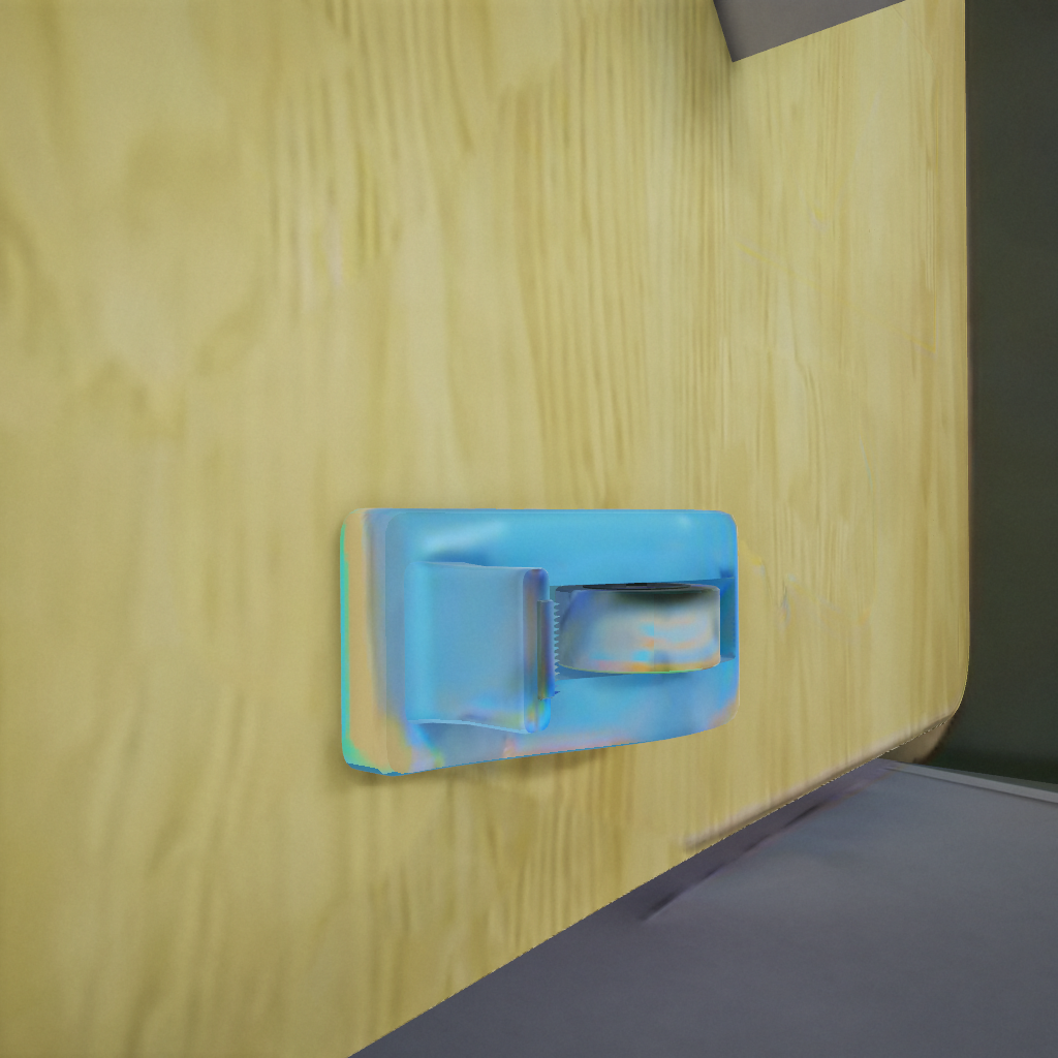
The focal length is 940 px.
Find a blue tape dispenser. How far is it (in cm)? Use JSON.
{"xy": [471, 587], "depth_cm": 18.1}
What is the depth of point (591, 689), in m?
0.211
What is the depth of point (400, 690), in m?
0.188
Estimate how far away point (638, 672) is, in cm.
20.5
